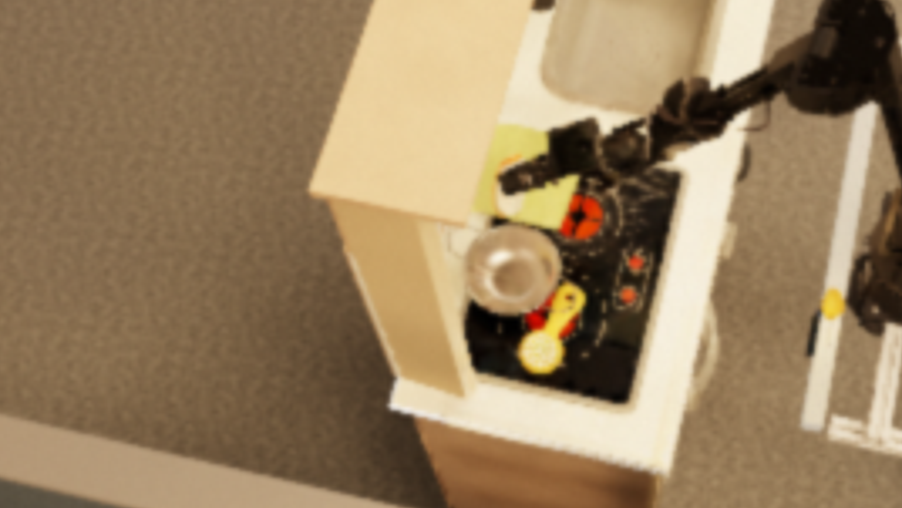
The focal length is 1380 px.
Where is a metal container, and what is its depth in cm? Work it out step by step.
Position in the image: (516, 267)
Edge pixels: (461, 269), (561, 269)
Size in the image = 561 - 461 = 100 px
True size ≈ 10.0 cm
Depth = focal length × true size / size in the image = 1380 × 10.0 / 100 = 138.0 cm
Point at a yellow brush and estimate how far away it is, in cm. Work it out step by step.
Position in the image: (540, 351)
Edge pixels: (533, 372), (567, 286)
Size in the image = √((567 - 533)² + (372 - 286)²) = 92 px
True size ≈ 9.7 cm
Depth = focal length × true size / size in the image = 1380 × 9.7 / 92 = 145.5 cm
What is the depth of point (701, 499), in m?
2.020
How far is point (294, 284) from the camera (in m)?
2.148
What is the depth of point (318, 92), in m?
2.274
